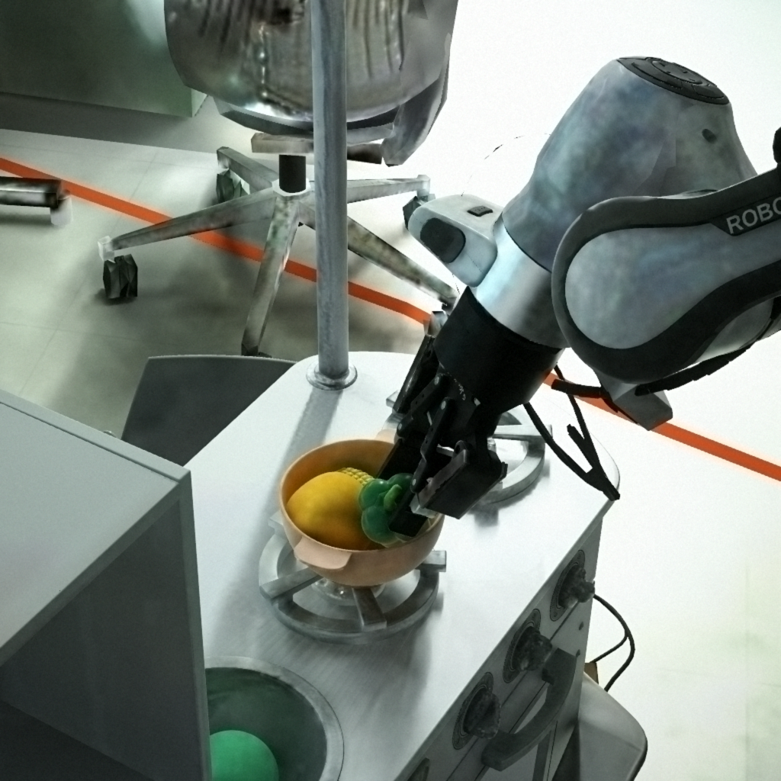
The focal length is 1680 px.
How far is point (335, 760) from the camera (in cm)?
109.5
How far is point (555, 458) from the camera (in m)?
1.340
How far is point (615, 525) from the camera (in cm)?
260.8
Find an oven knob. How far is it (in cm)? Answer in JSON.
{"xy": [541, 646], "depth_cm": 123.3}
